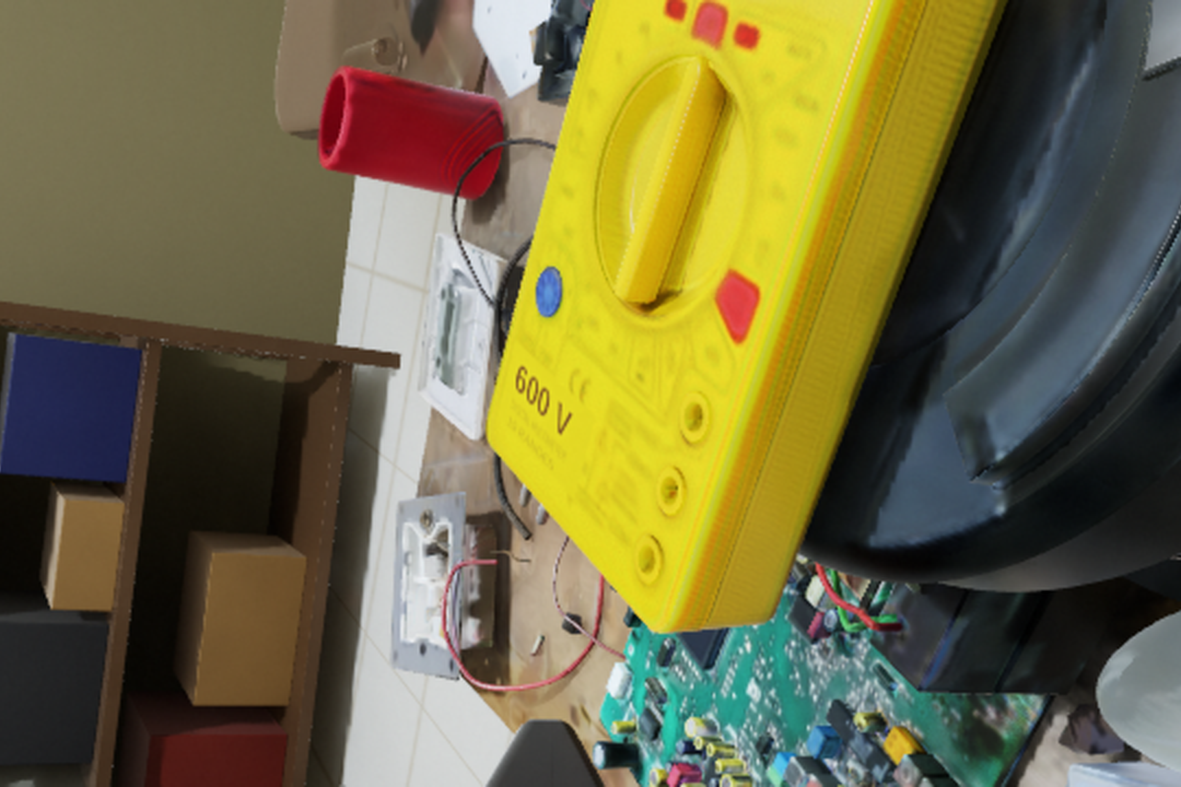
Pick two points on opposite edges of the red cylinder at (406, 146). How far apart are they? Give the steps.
Real size: about 5.2 cm
Edge pixels: (399, 183), (421, 81)
Size in the image = sqrt((421 - 399)^2 + (183 - 81)^2) = 104 px
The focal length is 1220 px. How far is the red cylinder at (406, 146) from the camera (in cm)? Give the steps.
Depth = focal length * real size / size in the image = 1220 * 5.2 / 104 = 61.0 cm
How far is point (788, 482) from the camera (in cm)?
19.2
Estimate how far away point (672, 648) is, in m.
0.422
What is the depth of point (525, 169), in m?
0.594
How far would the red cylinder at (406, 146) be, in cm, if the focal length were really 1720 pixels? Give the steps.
Depth = focal length * real size / size in the image = 1720 * 5.2 / 104 = 86.0 cm
